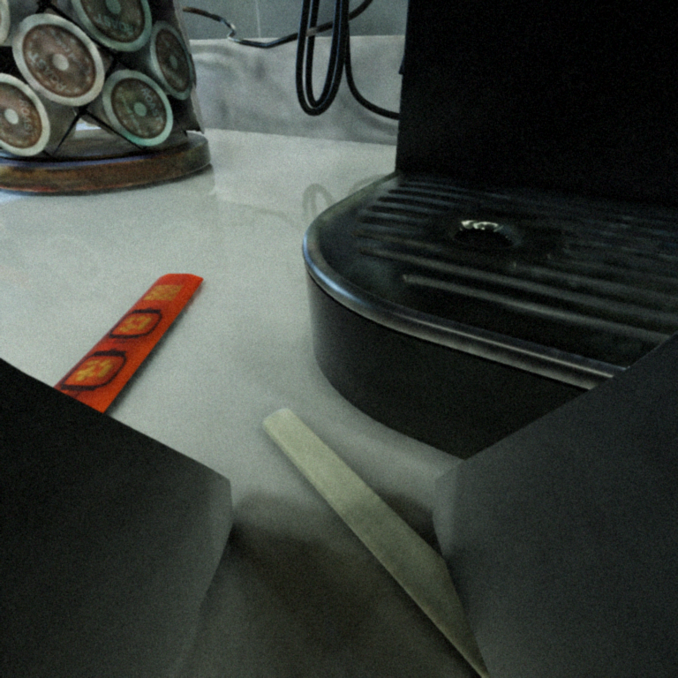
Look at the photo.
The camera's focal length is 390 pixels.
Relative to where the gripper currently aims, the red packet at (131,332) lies 7.5 cm left and 2.4 cm up.
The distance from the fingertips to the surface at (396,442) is 2.8 cm.
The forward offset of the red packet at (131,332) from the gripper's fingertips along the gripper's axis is 6.3 cm.
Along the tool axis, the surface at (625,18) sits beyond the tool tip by 7.5 cm.
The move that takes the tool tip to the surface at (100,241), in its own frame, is 13.8 cm left, 5.5 cm up and 15.9 cm forward.
